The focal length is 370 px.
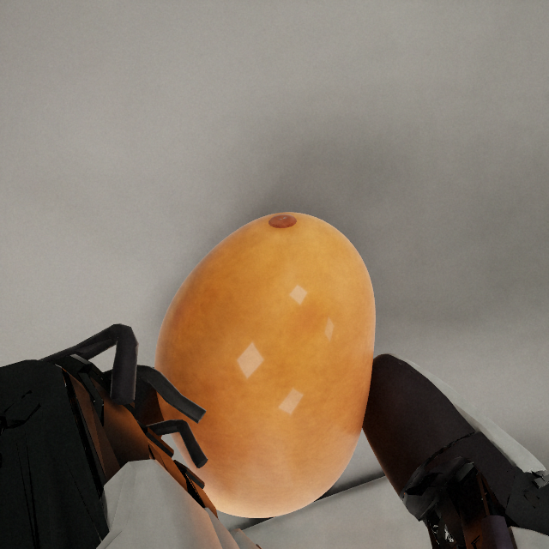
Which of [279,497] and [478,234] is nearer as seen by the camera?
[279,497]

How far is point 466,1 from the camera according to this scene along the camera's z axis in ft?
0.358

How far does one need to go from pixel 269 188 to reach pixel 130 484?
117 mm

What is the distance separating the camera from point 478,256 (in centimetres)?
14.6

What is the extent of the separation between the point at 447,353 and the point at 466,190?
75mm

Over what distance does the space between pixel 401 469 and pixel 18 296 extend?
0.513 feet

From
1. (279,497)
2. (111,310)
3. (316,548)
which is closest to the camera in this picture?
(279,497)

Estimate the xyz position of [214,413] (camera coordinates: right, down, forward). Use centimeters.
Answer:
(-1.4, 3.3, 8.6)

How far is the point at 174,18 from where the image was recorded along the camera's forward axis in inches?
4.36

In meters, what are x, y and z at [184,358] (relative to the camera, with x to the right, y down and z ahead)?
(-0.021, 0.020, 0.086)

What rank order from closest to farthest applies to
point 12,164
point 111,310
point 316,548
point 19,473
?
point 19,473, point 12,164, point 111,310, point 316,548

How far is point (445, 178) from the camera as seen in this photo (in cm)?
13.2

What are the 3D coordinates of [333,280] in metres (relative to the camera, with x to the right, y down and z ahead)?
(0.013, 0.001, 0.082)

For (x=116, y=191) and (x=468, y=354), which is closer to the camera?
(x=116, y=191)

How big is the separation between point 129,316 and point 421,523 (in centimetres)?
16.1

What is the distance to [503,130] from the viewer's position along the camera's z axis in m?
0.125

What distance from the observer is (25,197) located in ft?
0.441

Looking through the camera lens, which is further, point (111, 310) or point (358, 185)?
point (111, 310)

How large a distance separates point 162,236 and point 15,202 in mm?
54

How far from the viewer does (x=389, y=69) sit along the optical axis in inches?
4.60

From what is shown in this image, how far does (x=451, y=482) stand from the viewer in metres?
0.090

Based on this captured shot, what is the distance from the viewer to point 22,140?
12.6cm

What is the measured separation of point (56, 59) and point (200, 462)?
126mm
